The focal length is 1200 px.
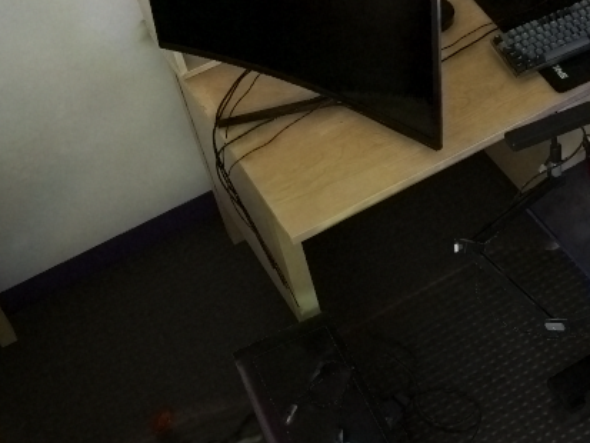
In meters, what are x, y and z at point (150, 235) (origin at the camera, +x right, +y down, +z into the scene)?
(-0.412, 0.037, 3.535)

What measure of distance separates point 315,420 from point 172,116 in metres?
1.087

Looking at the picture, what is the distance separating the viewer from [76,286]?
3.519m

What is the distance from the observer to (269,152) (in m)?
2.656

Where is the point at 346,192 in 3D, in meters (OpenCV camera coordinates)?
(0.109, -0.062, 2.539)

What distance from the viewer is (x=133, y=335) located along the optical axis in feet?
11.053

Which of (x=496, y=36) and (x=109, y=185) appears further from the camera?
(x=109, y=185)

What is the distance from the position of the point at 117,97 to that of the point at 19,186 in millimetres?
346

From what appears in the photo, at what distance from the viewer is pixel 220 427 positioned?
10.255 ft

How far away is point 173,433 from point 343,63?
1.175 m

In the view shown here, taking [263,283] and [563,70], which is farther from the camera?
[263,283]

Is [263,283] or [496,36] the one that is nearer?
[496,36]

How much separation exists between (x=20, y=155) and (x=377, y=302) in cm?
101.0

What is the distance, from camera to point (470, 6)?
9.352ft

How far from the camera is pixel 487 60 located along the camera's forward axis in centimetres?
271.9

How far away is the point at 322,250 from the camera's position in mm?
3436

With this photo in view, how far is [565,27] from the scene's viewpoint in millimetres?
2692

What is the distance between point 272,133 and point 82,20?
61.0 centimetres

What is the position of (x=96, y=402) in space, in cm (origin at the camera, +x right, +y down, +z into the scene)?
(-51.5, 47.2, 325.0)

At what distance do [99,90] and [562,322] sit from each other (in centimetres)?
158.0

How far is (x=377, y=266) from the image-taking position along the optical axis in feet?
11.031
